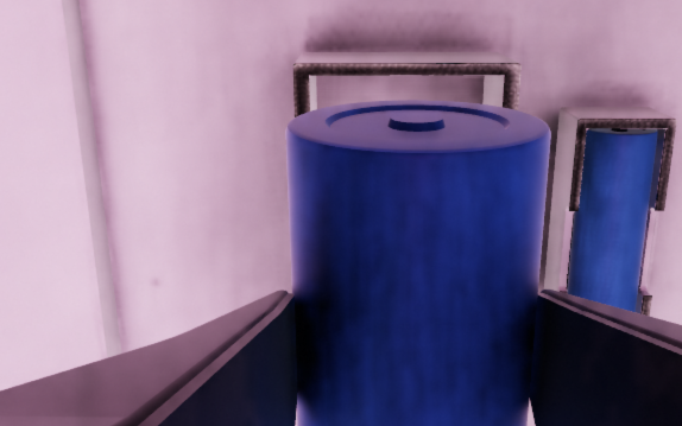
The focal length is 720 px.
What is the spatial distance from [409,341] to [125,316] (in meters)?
0.10

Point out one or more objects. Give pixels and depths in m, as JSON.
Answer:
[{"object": "large blue cylinder", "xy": [410, 202], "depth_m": 0.076}]

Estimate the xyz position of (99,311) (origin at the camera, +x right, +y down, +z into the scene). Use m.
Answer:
(-0.051, 0.021, 0.154)

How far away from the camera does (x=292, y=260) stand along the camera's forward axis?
0.09 m

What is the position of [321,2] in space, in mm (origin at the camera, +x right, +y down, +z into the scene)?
(-4, -41, 143)

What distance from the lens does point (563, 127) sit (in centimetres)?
14.5

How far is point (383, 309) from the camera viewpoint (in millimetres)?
81

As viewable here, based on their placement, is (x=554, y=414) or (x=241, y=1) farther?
(x=241, y=1)

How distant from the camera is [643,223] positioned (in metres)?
0.14

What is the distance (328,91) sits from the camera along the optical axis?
0.15 meters

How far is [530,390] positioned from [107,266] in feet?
0.33

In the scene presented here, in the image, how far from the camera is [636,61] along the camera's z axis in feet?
0.47

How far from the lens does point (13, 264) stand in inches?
5.97

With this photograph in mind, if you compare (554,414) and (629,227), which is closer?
(554,414)

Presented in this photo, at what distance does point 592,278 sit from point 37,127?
0.11 metres

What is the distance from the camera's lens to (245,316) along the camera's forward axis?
7.1 cm

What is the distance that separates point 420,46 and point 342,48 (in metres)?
0.01

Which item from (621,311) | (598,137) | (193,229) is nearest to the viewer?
(621,311)
